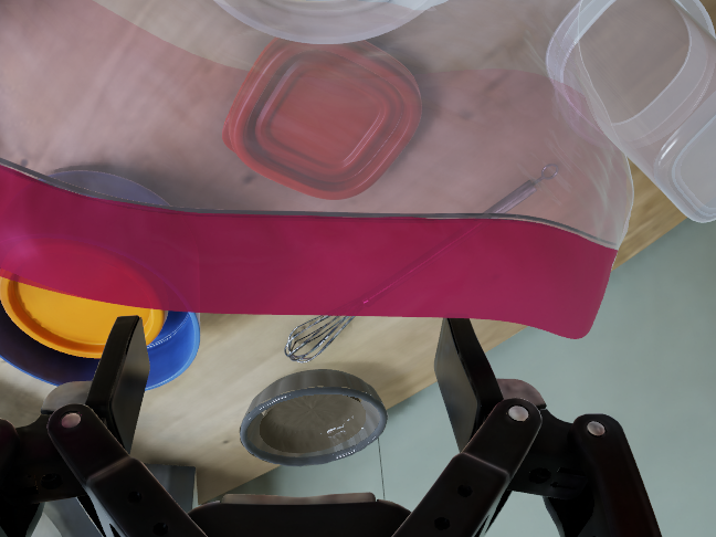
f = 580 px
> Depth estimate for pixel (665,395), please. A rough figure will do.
27 centimetres
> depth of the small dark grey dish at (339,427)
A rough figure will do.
38 centimetres
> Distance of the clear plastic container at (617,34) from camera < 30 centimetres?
yes
